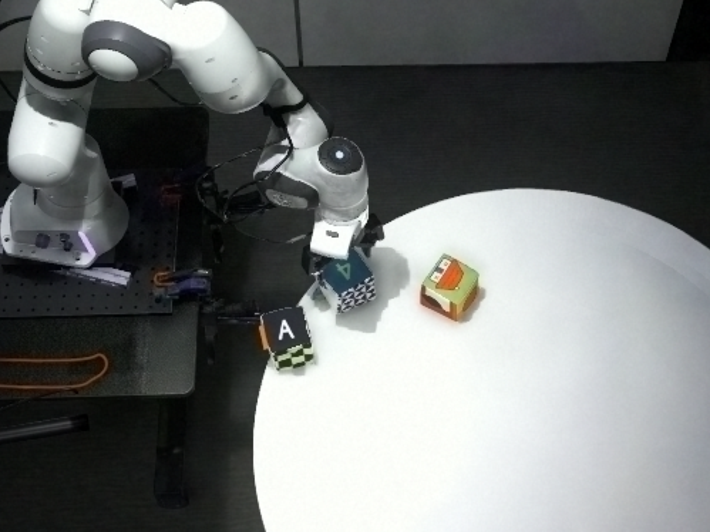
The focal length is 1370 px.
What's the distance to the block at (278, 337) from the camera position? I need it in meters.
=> 2.37 m
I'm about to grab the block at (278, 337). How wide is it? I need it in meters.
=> 0.08 m
